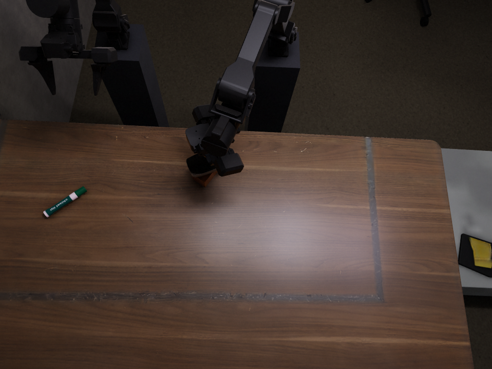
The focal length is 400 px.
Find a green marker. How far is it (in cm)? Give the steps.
Position in the image: (50, 211)
Opposite edges: (45, 214), (75, 194)
Apparent size = sqrt((75 - 45)^2 + (214 - 194)^2) = 36 px
Actual size ≈ 9.0 cm
Distance = focal length * actual size / apparent size = 400 * 9.0 / 36 = 100.0 cm
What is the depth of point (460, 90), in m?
2.313
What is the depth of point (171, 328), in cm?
97.3
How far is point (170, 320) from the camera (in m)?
0.979
